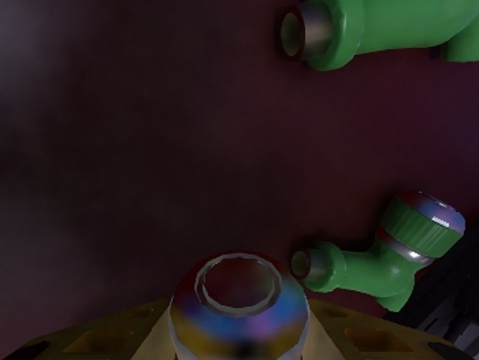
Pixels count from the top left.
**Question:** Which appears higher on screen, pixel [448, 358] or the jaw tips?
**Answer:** The jaw tips.

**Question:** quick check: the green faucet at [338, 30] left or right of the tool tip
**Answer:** Right.

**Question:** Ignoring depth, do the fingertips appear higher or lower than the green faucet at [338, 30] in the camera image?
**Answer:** Lower.

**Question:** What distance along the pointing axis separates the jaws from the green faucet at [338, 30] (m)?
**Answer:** Approximately 0.05 m.

